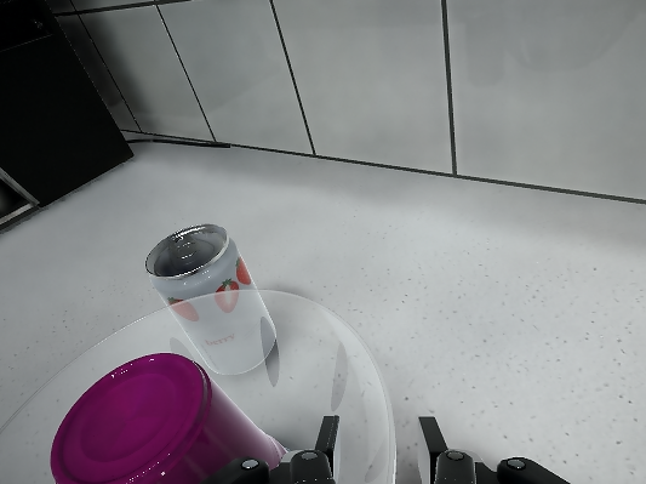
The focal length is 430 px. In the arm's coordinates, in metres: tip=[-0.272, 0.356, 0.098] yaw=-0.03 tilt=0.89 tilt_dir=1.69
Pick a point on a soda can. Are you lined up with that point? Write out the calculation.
Soda can: at (199, 254)
Going straight down, the gripper lands at: (386, 461)
Error right in the picture: about -0.111 m
Error up in the picture: about 0.117 m
Picture right, in the arm's axes = (cos(yaw), sin(yaw)) = (cos(-0.03), sin(-0.03)) = (1.000, -0.030)
Picture up, in the arm's axes = (-sin(yaw), cos(yaw)) = (0.030, 1.000)
Move = error right * picture right + error up * picture up = -0.111 * (1.000, -0.030) + 0.117 * (0.030, 1.000) = (-0.107, 0.120) m
New position = tip + move = (-0.272, 0.356) + (-0.107, 0.120) = (-0.379, 0.476) m
Length of the move = sqrt((-0.107)^2 + 0.120^2) = 0.161 m
Lined up (within 0.02 m)? 0.161 >= 0.02, so no
